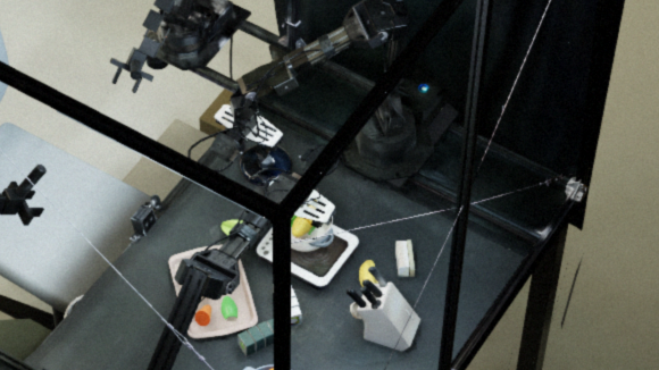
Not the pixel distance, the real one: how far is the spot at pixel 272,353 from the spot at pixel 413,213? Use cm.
47 cm
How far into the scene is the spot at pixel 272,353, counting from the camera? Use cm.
437 cm
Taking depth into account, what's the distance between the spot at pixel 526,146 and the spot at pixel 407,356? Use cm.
59 cm
